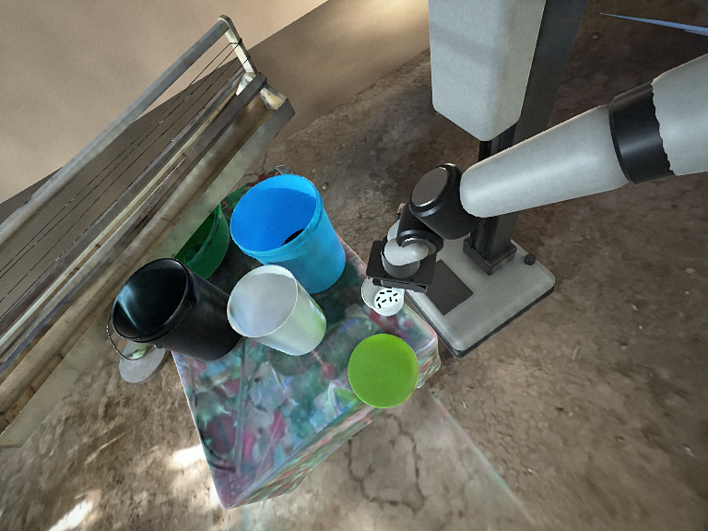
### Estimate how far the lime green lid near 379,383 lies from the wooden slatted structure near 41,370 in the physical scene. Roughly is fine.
73 centimeters

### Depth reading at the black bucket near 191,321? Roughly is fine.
59 centimeters

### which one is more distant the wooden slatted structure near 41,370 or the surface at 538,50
the wooden slatted structure near 41,370

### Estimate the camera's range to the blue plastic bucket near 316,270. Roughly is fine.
65 centimeters

